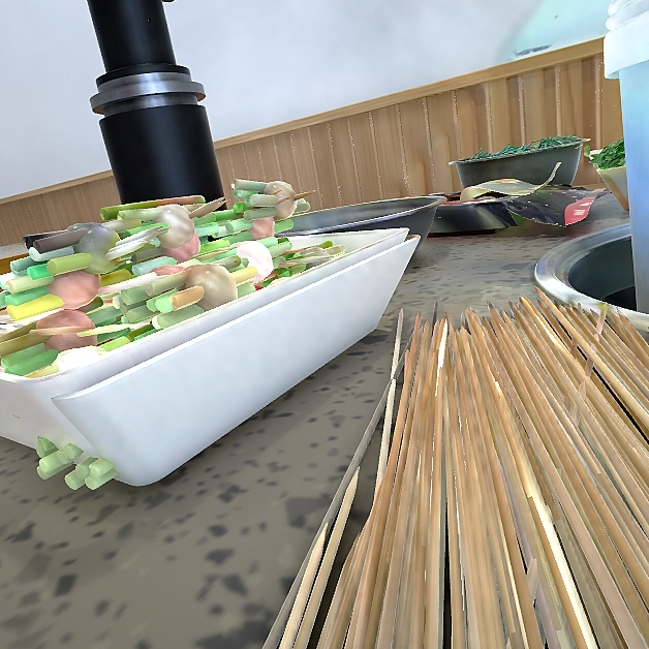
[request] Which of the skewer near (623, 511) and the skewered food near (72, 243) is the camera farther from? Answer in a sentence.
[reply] Of the skewer near (623, 511) and the skewered food near (72, 243), the more remote from the camera is the skewered food.
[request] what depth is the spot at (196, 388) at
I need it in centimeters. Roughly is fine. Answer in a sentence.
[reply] The range from the camera to the spot at (196, 388) is 19 cm.
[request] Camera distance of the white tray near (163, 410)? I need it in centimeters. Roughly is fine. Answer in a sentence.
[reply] The z-distance from the camera to the white tray near (163, 410) is 18 cm.
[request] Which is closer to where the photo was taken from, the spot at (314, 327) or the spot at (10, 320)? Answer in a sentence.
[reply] Comparing the spot at (314, 327) with the spot at (10, 320), the nearer to the camera is the spot at (314, 327).
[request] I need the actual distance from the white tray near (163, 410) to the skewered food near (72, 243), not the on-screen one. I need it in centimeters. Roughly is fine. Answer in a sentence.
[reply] Measured point to point, the white tray near (163, 410) and the skewered food near (72, 243) are 8 cm apart.
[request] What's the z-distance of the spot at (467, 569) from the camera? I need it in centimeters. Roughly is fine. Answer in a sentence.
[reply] From the viewpoint of this photo, the spot at (467, 569) is 11 cm away.
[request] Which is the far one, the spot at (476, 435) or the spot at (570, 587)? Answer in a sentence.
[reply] Depth comparison of the spot at (476, 435) and the spot at (570, 587): the farther is the spot at (476, 435).
